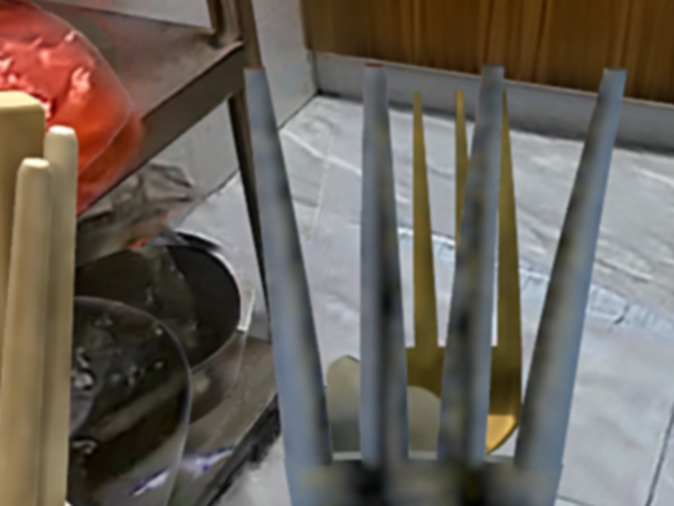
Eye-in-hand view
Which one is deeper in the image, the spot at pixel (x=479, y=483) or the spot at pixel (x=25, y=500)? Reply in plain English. It's the spot at pixel (x=25, y=500).
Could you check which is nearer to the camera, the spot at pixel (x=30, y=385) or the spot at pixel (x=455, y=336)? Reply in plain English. The closer one is the spot at pixel (x=455, y=336).
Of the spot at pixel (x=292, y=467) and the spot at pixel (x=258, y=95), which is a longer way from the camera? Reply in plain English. Looks like the spot at pixel (x=292, y=467).
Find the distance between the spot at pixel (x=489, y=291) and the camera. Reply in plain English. It's roughly 6.0 cm from the lens.
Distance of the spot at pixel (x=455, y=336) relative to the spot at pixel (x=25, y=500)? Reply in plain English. Close to 8.6 cm.
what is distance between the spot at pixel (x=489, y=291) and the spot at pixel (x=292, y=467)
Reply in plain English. approx 2.8 cm
